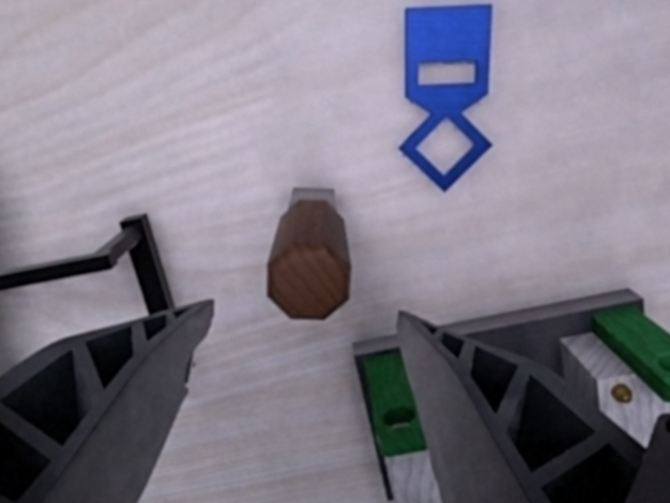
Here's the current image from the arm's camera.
Need depth of the blue slotted plate located at column 438, row 40 from the camera. Use cm. Format: JSON
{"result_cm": 18.8}

Need depth of the spot at column 348, row 90 from the camera. Use cm. Format: JSON
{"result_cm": 19.7}

Need depth of the rack located at column 148, row 271 from the camera. Use cm. Format: JSON
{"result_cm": 21.4}

Need depth of the spot at column 539, row 59 from the camera. Use cm. Format: JSON
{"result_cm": 19.5}

